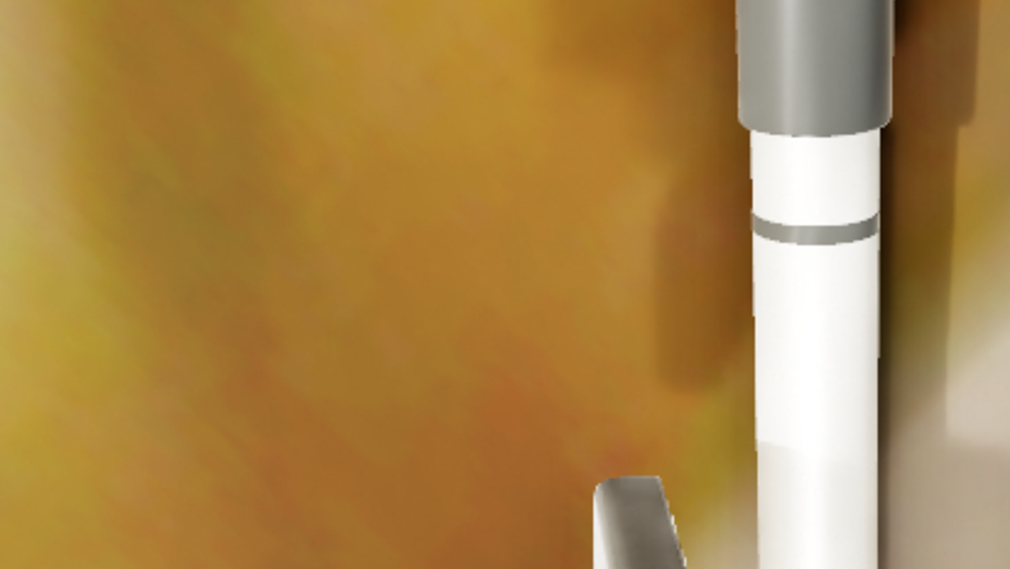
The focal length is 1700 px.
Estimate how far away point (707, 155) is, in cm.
17.8
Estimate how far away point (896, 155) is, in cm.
17.7
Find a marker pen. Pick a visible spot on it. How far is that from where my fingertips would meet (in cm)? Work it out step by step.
Where the fingertips would meet: at (862, 555), depth ≈ 16.5 cm
Marker pen: at (815, 567), depth ≈ 17.5 cm
Forward = object depth - fingertip depth = 17.5 - 16.5 = 1.0 cm
Right of the fingertips ≈ -0.2 cm
Down from the fingertips ≈ 0.3 cm
Distance = sqrt(forward^2 + right^2 + down^2) = sqrt(1.0^2 + (-0.2)^2 + 0.3^2) = 1.1 cm
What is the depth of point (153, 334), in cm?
18.9
